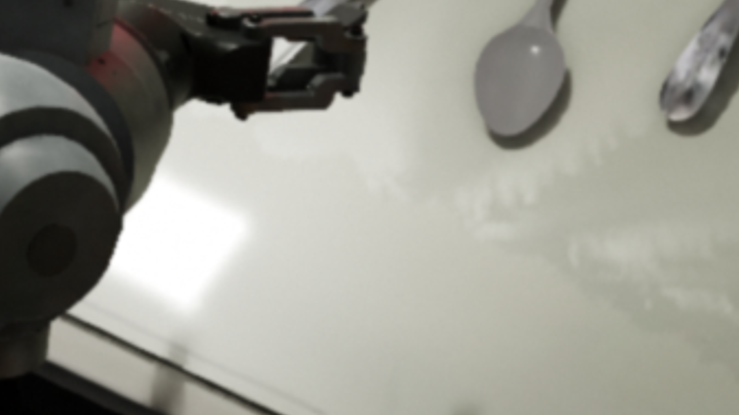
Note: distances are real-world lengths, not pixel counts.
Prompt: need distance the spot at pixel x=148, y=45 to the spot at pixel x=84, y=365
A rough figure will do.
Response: 1 ft

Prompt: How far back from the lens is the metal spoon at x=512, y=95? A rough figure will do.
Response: 6 ft

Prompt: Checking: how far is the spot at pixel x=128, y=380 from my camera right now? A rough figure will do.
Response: 6 ft

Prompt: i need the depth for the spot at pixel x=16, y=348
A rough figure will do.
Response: 5 ft

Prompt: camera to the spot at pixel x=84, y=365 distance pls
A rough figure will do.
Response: 6 ft

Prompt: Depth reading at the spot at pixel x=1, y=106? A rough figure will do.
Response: 4 ft

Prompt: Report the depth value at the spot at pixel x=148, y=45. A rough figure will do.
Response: 5 ft

